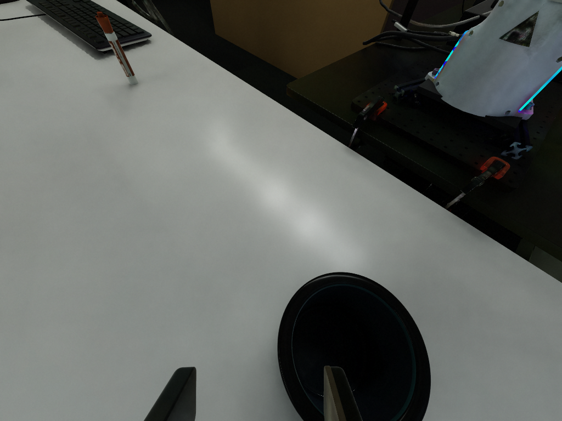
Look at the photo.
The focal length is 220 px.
Input: fingertips to pixel (519, 228) under 80 cm?
(A) No
(B) Yes
Output: (B) Yes
Input: what sideways move puts the gripper in line with pixel (246, 151)?
(A) 5.4 cm left
(B) 5.4 cm right
Output: (A) 5.4 cm left
Input: Would the hand remain short of pixel (246, 151) following a 50 cm forward move along its axis?
(A) Yes
(B) No
Output: (B) No
Input: What's the lateral misalignment of pixel (255, 382) relative to the jaws?
Output: 1.7 cm left
Input: Looking through the gripper camera, what's the vertical distance between the gripper's aim line and pixel (246, 151)?
(A) 17.6 cm up
(B) 17.6 cm down
Output: (A) 17.6 cm up
Input: How far ahead, along the approach direction, is pixel (255, 382) from the gripper fingers?
(A) 54.7 cm
(B) 12.3 cm
(C) 25.9 cm
Output: (B) 12.3 cm
